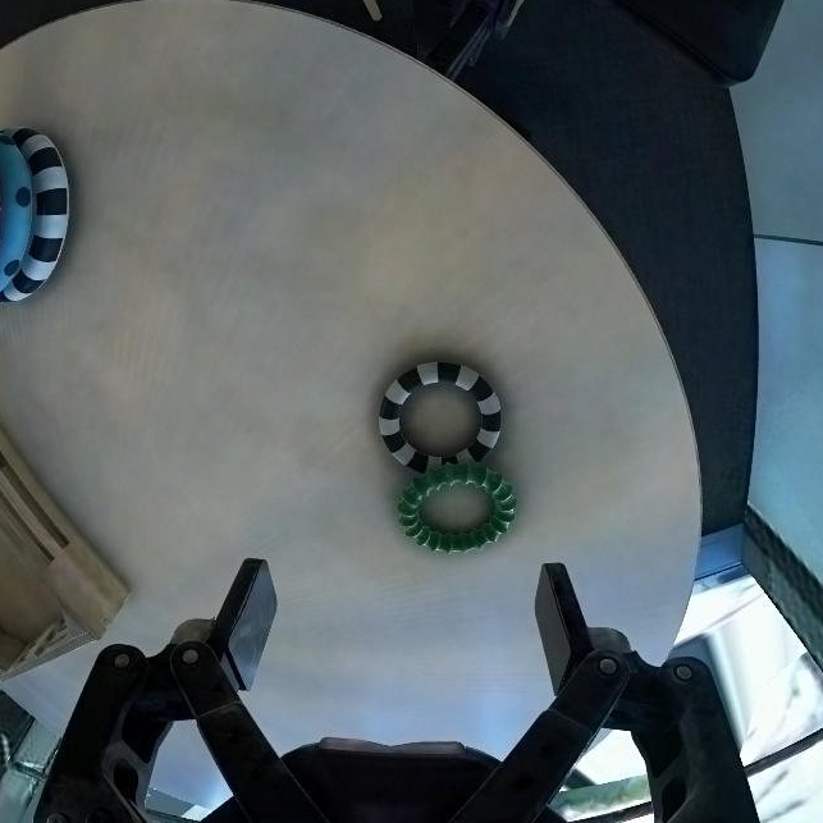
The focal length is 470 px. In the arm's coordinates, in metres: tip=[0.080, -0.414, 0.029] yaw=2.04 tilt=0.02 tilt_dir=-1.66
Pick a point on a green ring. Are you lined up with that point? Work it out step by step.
Green ring: at (448, 474)
Spot straight below the gripper: (415, 436)
Offset right in the image ≈ 0.017 m
Offset up in the image ≈ -0.011 m
Image right, in the arm's axes = (cos(yaw), sin(yaw)) = (cos(2.04), sin(2.04)) = (-0.452, 0.892)
Image up, in the arm's axes = (-sin(yaw), cos(yaw)) = (-0.892, -0.452)
Move = offset right * image right + offset up * image up = 0.017 * (-0.452, 0.892) + (-0.011) * (-0.892, -0.452) = (0.002, 0.020) m
New position = tip + move = (0.080, -0.414) + (0.002, 0.020) = (0.082, -0.394) m
Distance to move = sqrt(0.002^2 + 0.020^2) = 0.02010 m
Lined up (within 0.02 m)? 0.02010 >= 0.02, so no
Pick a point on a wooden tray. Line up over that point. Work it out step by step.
Wooden tray: at (10, 516)
Spot straight below the gripper: (415, 436)
Offset right in the image ≈ -0.335 m
Offset up in the image ≈ -0.083 m
Image right, in the arm's axes = (cos(yaw), sin(yaw)) = (cos(2.04), sin(2.04)) = (-0.452, 0.892)
Image up, in the arm's axes = (-sin(yaw), cos(yaw)) = (-0.892, -0.452)
Move = offset right * image right + offset up * image up = -0.335 * (-0.452, 0.892) + (-0.083) * (-0.892, -0.452) = (0.225, -0.261) m
New position = tip + move = (0.080, -0.414) + (0.225, -0.261) = (0.305, -0.675) m
Distance to move = sqrt(0.225^2 + (-0.261)^2) = 0.345 m
Already lined up (within 0.02 m)? 0.345 >= 0.02, so no
